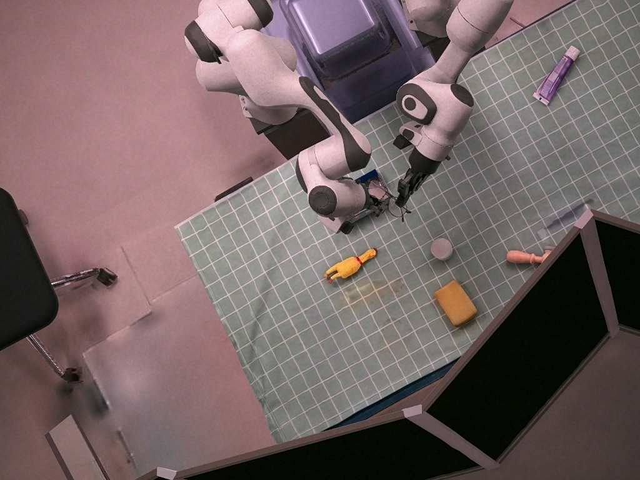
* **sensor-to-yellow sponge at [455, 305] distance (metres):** 4.64
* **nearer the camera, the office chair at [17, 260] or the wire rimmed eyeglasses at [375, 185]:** wire rimmed eyeglasses
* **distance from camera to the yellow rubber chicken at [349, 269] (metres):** 4.72
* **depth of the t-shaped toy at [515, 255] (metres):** 4.63
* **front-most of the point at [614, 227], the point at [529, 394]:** point at [614, 227]
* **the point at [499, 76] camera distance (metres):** 4.76
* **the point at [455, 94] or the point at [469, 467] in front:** point at [455, 94]
